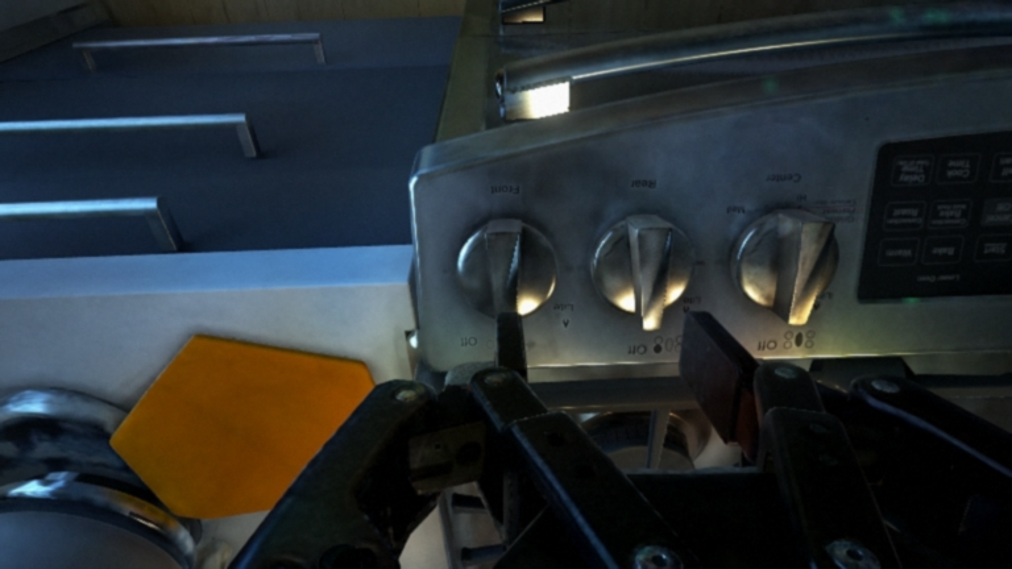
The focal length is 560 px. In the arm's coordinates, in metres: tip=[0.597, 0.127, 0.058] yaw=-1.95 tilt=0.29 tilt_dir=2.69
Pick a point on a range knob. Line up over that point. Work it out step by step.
Range knob: at (507, 262)
Spot straight below the gripper: (559, 156)
Gap right in the picture ~ -0.025 m
Gap up in the picture ~ -0.031 m
Picture right, in the arm's axes = (cos(yaw), sin(yaw)) = (cos(-1.95), sin(-1.95)) = (-0.370, -0.929)
Picture up, in the arm's axes = (-sin(yaw), cos(yaw)) = (0.929, -0.370)
Move = gap right * picture right + gap up * picture up = -0.025 * (-0.370, -0.929) + (-0.031) * (0.929, -0.370) = (-0.020, 0.035) m
Target = tip + move = (0.597, 0.127) + (-0.020, 0.035) = (0.577, 0.162) m
Length of the move = sqrt((-0.020)**2 + 0.035**2) = 0.040 m
Lined up already (within 0.02 m)? 0.040 >= 0.02, so no
